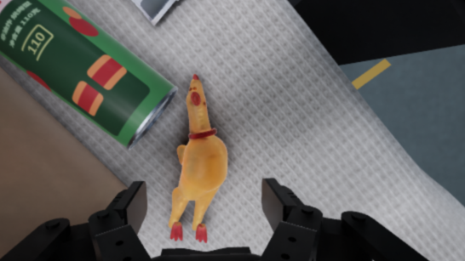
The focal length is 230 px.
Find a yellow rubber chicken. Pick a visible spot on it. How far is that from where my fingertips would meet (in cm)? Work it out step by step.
Where the fingertips would meet: at (204, 193), depth ≈ 14.8 cm
Yellow rubber chicken: at (210, 150), depth ≈ 20.2 cm
Forward = object depth − fingertip depth = 20.2 − 14.8 = 5.4 cm
Right of the fingertips ≈ 0.7 cm
Down from the fingertips ≈ -2.1 cm
Distance = √(forward² + right² + down²) = √(5.4² + 0.7² + (-2.1)²) = 5.8 cm
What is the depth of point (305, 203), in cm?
24.4
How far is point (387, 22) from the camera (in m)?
0.288
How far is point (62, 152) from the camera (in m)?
0.193
